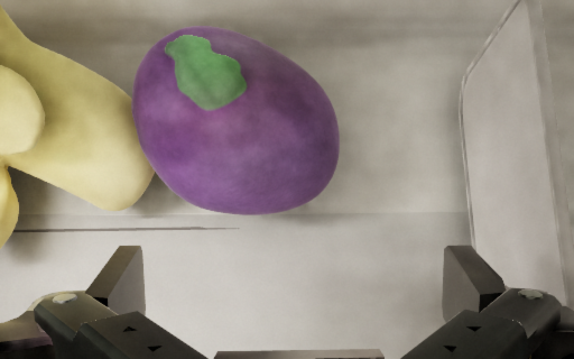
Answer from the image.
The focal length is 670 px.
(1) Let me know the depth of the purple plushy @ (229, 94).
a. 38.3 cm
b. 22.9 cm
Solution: b
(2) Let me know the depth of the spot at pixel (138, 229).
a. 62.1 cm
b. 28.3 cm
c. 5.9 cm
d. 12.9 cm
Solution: b
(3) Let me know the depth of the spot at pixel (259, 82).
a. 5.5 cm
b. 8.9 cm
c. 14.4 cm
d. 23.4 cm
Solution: d
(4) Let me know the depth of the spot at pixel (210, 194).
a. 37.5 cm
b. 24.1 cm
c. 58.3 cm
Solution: b
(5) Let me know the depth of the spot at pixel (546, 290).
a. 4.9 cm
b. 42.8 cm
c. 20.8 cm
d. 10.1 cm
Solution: c
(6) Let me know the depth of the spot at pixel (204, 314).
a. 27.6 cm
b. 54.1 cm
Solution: a
